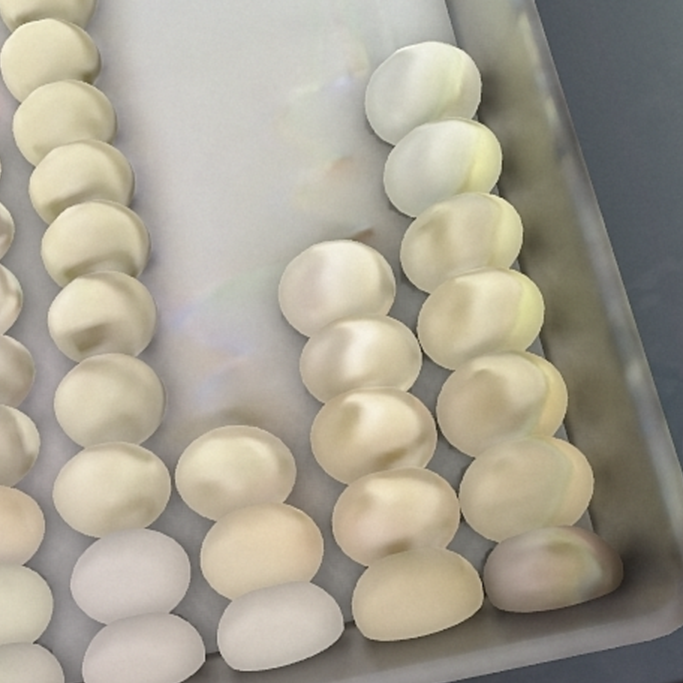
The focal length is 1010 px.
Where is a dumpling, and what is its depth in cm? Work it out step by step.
Location: (141, 486)
Opposite edges: (54, 500), (169, 475)
Size in pixels = sqrt((169 - 54)^2 + (500 - 475)^2) = 118 px
Real size ≈ 4.7 cm
Depth = focal length * real size / size in pixels = 1010 * 4.7 / 118 = 40.2 cm
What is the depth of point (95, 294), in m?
0.421
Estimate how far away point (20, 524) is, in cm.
41.8
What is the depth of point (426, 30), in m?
0.438
